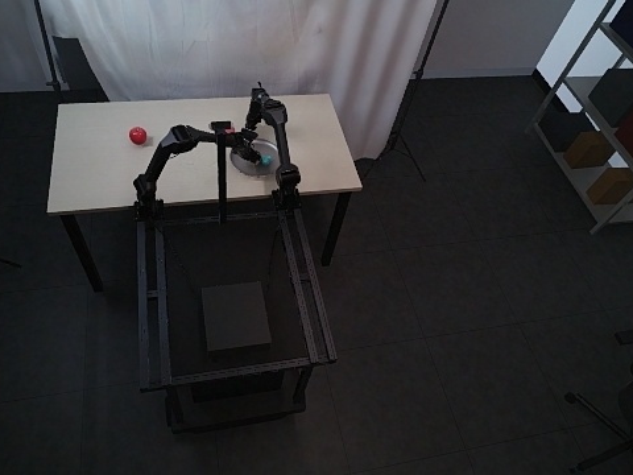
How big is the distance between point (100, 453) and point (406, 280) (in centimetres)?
186.6

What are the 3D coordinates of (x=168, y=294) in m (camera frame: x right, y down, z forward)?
(-0.578, 0.224, 1.883)

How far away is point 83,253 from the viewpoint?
233.8 cm

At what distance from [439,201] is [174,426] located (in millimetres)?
2242

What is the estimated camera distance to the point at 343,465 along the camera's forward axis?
2.32 meters

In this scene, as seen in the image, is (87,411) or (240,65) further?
(240,65)

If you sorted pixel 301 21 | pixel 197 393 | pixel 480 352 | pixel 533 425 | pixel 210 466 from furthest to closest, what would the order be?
pixel 480 352 > pixel 533 425 > pixel 301 21 > pixel 210 466 > pixel 197 393

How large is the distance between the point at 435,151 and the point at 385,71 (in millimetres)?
1088

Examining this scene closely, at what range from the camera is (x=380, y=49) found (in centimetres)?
265.0

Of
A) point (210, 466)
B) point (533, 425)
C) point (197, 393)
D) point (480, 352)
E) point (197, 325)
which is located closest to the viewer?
point (197, 325)

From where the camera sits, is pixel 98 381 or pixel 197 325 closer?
pixel 197 325

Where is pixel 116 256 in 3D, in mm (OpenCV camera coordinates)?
(-1155, 111, 2784)

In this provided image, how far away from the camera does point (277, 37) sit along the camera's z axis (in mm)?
2451

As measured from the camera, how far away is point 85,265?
95.19 inches

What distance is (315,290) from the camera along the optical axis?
1.97 metres

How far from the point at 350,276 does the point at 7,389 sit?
1.87m

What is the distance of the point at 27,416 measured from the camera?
222.9 centimetres

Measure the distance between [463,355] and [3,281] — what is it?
255.5 centimetres

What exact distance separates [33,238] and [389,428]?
2.24m

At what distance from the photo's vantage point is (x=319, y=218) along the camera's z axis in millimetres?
3164

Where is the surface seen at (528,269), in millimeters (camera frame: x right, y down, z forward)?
(1348, 206, 3163)

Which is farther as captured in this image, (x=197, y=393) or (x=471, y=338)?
(x=471, y=338)

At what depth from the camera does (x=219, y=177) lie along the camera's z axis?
73.74 inches
